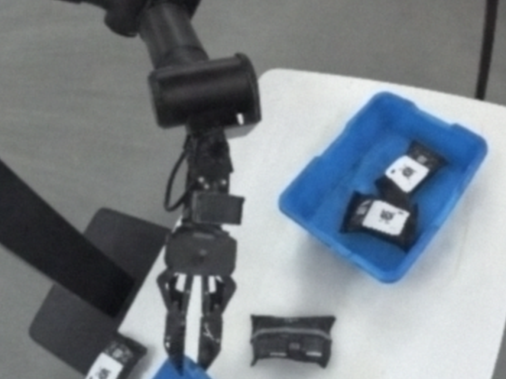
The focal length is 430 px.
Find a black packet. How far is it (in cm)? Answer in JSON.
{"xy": [318, 340], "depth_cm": 59.7}
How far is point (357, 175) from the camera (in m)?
0.745
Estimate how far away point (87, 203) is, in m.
2.048
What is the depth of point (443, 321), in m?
0.570
